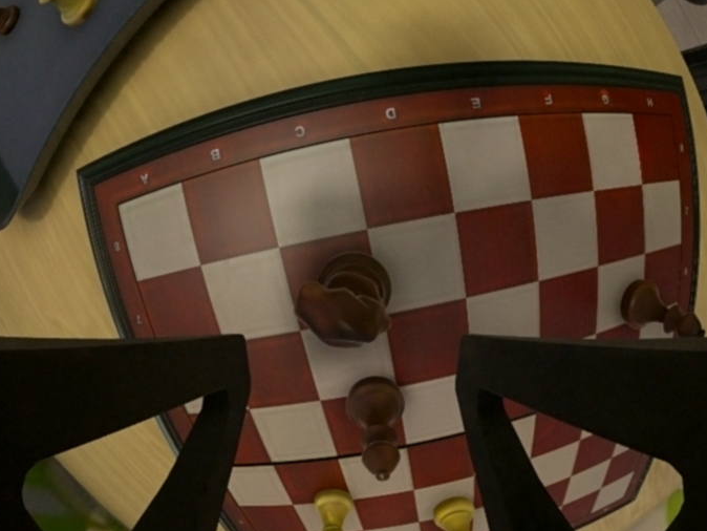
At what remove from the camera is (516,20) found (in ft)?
0.440

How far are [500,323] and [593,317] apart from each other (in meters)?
0.053

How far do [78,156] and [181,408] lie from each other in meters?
0.152

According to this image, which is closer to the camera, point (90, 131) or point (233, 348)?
point (233, 348)

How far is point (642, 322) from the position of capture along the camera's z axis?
12.8cm

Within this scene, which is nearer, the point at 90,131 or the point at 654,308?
the point at 654,308

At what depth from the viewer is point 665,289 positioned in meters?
0.137

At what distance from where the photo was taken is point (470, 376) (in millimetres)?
66

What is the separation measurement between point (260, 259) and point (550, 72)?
0.146m

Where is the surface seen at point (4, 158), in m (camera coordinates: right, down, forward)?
(-0.237, -0.075, 0.142)

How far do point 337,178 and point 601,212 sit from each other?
0.119 m

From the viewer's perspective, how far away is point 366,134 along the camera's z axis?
12.3 centimetres

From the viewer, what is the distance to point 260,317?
138 millimetres

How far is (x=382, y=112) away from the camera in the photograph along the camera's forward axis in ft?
0.399

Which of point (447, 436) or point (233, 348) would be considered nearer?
point (233, 348)

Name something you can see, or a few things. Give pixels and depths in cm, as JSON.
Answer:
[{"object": "yellow pawn", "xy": [329, 506], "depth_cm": 15.0}]

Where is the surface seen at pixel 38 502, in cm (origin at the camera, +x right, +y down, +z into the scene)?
(-26.4, 19.5, 15.3)

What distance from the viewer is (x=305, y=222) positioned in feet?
0.427
